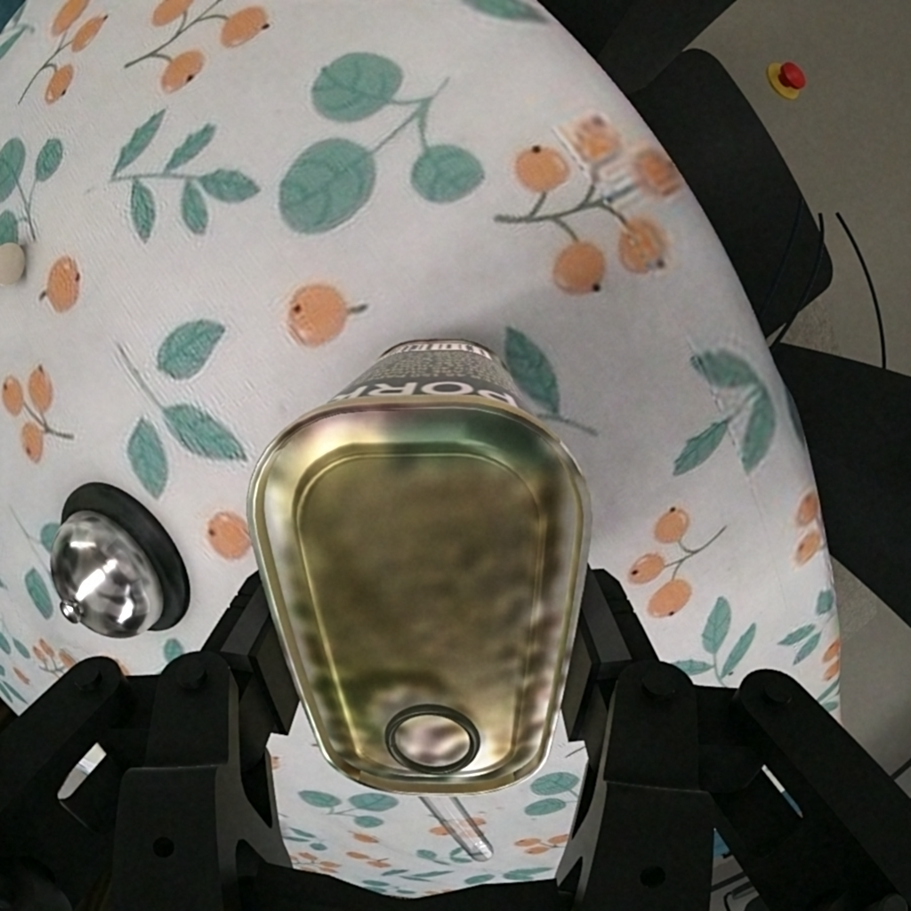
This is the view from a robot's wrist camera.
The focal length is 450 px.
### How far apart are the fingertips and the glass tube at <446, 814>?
roughly 0.231 m

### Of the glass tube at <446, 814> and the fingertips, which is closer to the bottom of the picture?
the glass tube at <446, 814>

